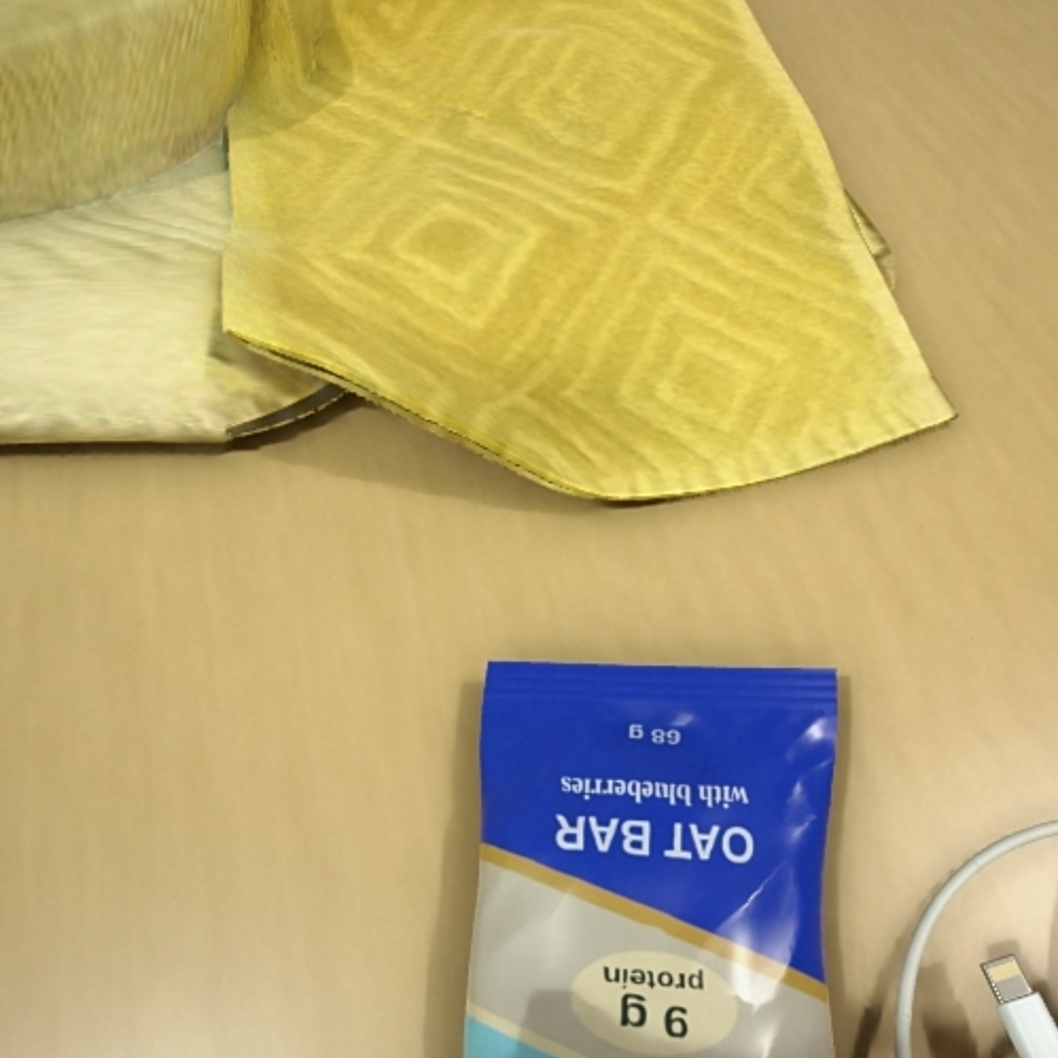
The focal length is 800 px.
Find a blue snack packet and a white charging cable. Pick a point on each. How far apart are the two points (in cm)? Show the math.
Blue snack packet: at (668, 785), depth: about 15.0 cm
White charging cable: at (921, 931), depth: about 15.3 cm
Difference in the image plane: about 5.7 cm
Depth difference = 15.3 - 15.0 = 0.3 cm
Distance = sqrt(difference in the image plane^2 + depth difference^2) = sqrt(5.7^2 + 0.3^2) = 5.7 cm
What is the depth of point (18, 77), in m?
0.190
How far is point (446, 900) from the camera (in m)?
0.159
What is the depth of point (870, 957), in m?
0.155
